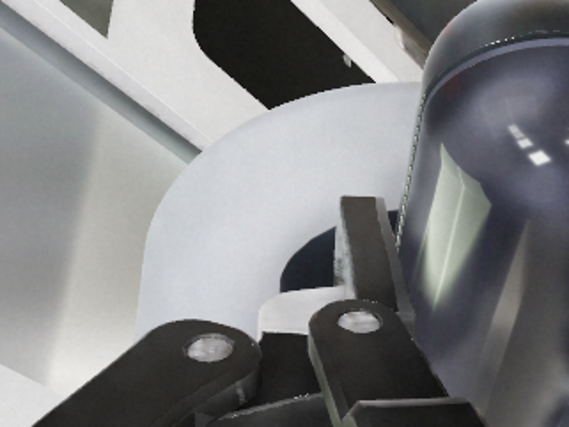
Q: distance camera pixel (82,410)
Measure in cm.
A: roughly 10.8 cm
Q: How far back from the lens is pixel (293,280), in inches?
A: roughly 7.5 in
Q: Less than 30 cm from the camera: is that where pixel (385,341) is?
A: yes
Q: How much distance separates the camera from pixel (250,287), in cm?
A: roughly 20.2 cm
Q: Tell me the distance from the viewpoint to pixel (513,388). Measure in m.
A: roughly 0.144 m
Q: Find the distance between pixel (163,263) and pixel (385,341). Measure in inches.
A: roughly 4.5 in
